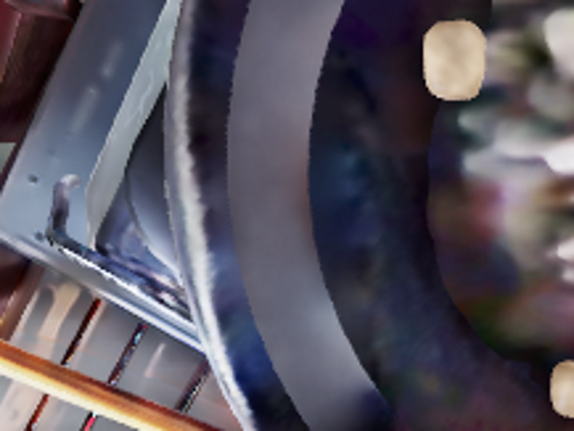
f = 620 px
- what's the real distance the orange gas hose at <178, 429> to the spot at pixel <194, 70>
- Approximately 0.248 m.
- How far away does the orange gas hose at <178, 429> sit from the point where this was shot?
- Approximately 0.355 m.
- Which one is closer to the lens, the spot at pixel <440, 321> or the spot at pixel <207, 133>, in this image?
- The spot at pixel <207, 133>.
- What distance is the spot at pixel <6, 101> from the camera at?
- Approximately 1.200 m.
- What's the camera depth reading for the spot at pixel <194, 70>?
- Approximately 0.161 m.
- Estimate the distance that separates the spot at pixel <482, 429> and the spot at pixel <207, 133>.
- Approximately 0.123 m.
